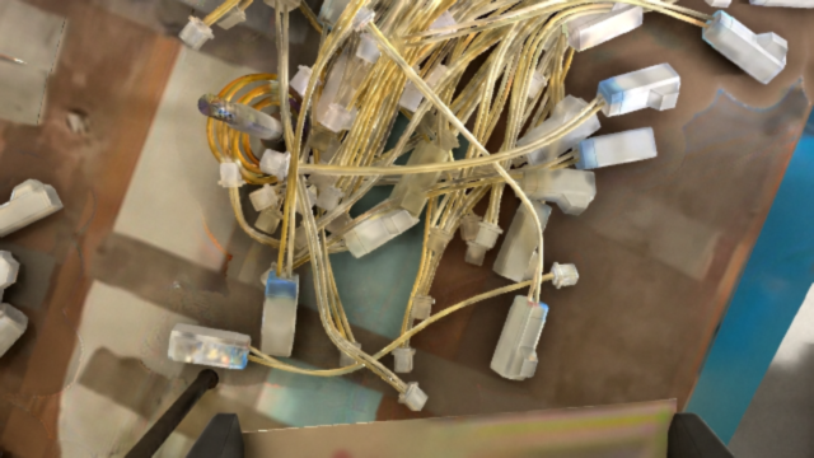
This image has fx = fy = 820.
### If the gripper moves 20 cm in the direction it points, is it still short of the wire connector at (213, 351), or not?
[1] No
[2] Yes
1

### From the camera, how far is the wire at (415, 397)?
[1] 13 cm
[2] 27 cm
2

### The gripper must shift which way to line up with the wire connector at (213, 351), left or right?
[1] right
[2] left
2

